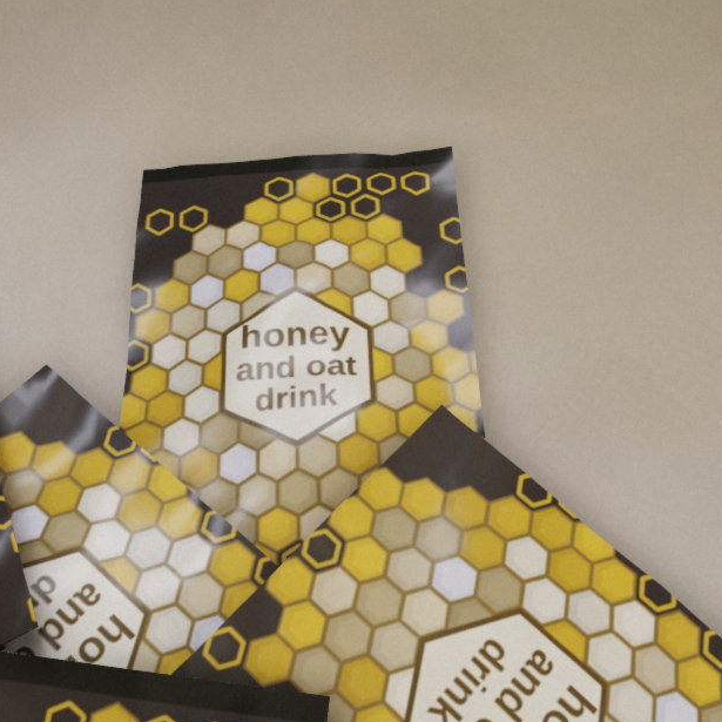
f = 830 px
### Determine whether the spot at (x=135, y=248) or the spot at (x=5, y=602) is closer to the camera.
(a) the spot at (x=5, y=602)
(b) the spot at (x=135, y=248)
a

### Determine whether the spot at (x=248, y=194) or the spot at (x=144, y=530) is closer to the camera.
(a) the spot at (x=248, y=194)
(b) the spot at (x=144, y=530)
b

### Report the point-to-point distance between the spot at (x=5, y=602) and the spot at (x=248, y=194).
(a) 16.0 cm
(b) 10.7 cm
b

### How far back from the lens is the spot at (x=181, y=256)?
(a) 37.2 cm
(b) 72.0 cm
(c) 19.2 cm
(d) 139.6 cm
c

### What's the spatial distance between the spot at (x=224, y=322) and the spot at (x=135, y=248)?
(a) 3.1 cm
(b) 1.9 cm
a

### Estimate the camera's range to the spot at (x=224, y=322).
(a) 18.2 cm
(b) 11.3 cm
a

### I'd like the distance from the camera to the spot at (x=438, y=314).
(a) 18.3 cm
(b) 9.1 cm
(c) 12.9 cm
a

